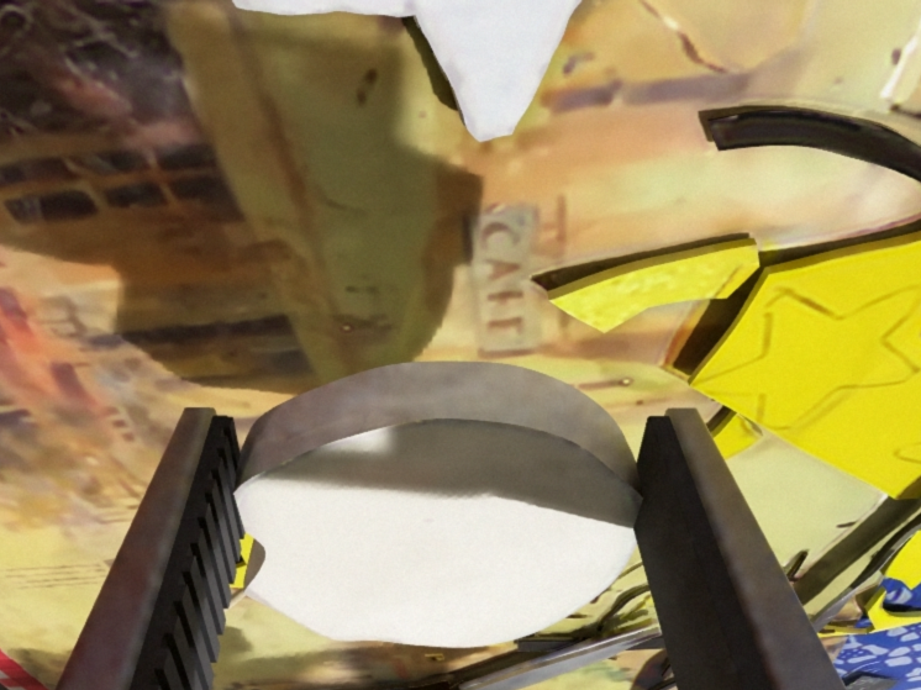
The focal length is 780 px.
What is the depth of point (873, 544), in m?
0.25
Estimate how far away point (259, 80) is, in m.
0.14
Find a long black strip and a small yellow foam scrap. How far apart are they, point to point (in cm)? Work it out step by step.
Long black strip: pixel (819, 131), depth ≈ 14.0 cm
Small yellow foam scrap: pixel (724, 273), depth ≈ 16.1 cm
Offset across the image ≈ 2.5 cm
Depth offset = 16.1 - 14.0 = 2.1 cm
Straight-line distance = √(offset across the image² + depth offset²) = √(2.5² + 2.1²) = 3.3 cm
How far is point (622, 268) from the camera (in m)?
0.16
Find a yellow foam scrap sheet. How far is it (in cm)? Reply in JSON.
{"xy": [782, 359], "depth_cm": 17.7}
